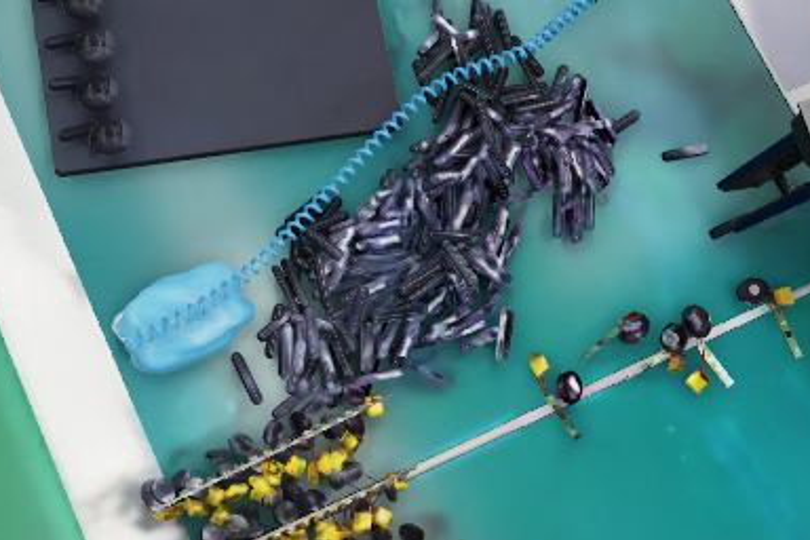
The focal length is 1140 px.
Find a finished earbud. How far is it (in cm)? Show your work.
Position in the image: (98, 49)
Endpoints: (46, 46), (113, 46)
Size in the image = 113 - 46 = 67 px
Real size ≈ 3.6 cm
Distance = focal length · real size / size in the image = 1140 · 3.6 / 67 = 61.3 cm
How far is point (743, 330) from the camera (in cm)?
60.6
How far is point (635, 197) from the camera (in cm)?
61.9
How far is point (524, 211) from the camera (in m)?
0.610
